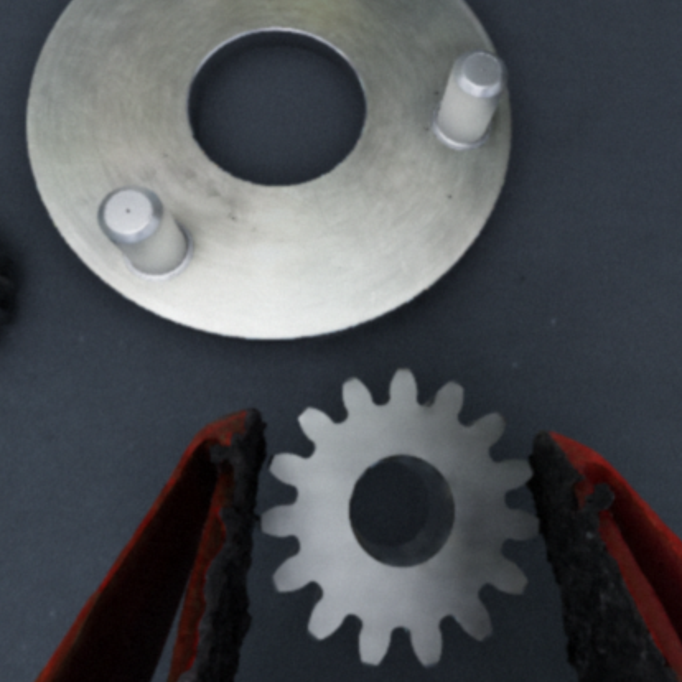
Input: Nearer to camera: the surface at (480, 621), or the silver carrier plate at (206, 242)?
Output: The surface at (480, 621), by the look of it.
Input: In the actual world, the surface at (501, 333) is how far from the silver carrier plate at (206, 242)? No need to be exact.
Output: About 3 inches, straight-line.
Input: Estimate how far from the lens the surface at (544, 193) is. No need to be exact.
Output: The depth is 7 inches.
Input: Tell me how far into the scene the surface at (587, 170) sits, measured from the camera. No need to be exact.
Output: Maybe 7 inches.
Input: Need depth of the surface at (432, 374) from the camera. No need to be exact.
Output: It's roughly 7 inches from the lens.
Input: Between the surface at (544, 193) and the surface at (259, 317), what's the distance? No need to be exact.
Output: Around 4 inches, point to point.
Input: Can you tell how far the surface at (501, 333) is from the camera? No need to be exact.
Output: The surface at (501, 333) sits about 7 inches away.
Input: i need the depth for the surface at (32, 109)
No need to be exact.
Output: The camera is 7 inches from the surface at (32, 109).
